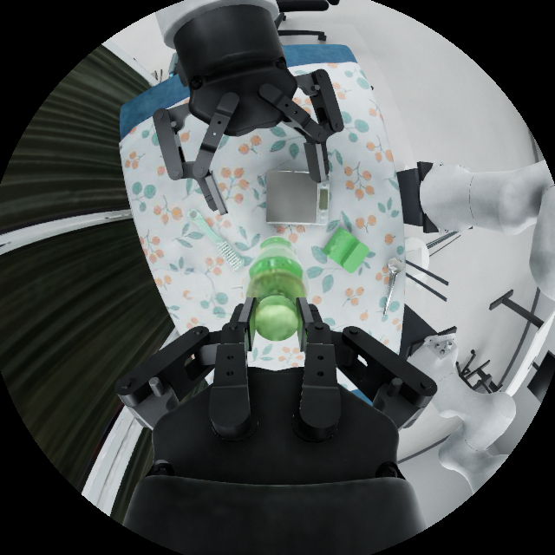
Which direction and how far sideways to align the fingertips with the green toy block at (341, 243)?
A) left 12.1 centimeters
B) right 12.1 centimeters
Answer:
B
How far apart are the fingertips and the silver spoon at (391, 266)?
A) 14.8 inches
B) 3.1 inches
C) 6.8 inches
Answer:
A
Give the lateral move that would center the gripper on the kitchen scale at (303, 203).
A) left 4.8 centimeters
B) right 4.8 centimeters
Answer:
B
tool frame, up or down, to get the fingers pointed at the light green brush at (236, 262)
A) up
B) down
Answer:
B
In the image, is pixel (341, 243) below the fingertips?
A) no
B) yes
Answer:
A
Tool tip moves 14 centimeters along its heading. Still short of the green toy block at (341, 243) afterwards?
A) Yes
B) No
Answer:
A
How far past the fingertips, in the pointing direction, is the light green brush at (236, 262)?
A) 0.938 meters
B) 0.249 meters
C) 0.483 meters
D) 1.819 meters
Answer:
B
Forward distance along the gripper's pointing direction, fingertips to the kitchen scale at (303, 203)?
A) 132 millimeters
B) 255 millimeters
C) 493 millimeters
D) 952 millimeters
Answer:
B
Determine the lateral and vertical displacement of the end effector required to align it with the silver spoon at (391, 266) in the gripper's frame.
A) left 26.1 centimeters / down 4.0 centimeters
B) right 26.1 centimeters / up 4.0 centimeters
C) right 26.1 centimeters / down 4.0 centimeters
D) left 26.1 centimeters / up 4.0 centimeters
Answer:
C
